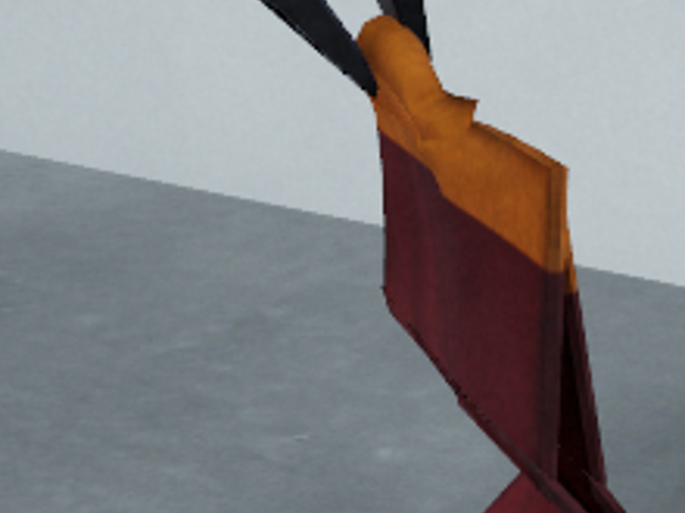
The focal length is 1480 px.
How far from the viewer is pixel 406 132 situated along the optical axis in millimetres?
376

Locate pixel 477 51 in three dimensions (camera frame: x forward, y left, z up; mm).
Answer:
(881, -81, 122)

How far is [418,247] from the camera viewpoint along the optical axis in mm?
399

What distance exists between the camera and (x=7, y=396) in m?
0.675

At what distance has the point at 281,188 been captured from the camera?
984mm

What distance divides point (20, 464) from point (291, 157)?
1.331 feet

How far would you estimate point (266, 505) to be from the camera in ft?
1.896

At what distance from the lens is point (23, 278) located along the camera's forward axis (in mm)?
829

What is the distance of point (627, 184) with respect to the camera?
852mm

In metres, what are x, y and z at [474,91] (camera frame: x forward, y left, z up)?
(0.889, -0.080, 0.099)

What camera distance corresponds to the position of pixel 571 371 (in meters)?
0.345

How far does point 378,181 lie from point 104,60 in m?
0.228

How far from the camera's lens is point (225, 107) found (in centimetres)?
99.1

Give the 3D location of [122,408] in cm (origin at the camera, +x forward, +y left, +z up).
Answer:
(66.3, 9.8, -6.8)

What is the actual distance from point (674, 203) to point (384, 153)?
1.504 ft
